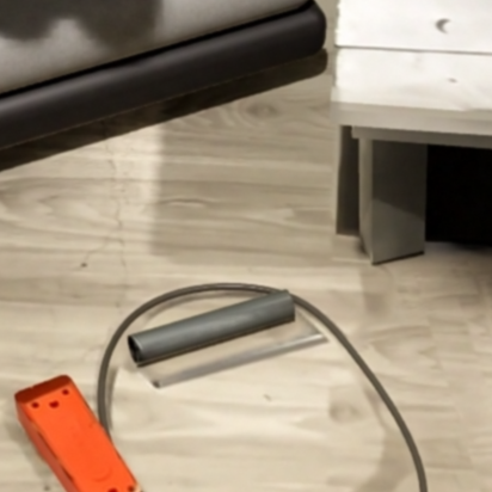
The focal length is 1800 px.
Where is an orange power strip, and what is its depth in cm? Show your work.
Pixel: (71, 456)
Edge pixels: (51, 469), (106, 434)
Apparent span = sqrt((106 - 51)^2 + (469 - 434)^2) = 65 px
Real span: about 6.3 cm
Distance = focal length * real span / apparent span = 1800 * 6.3 / 65 = 174.5 cm
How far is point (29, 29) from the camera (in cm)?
189.4
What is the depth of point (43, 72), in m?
1.92
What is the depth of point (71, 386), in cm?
179.4
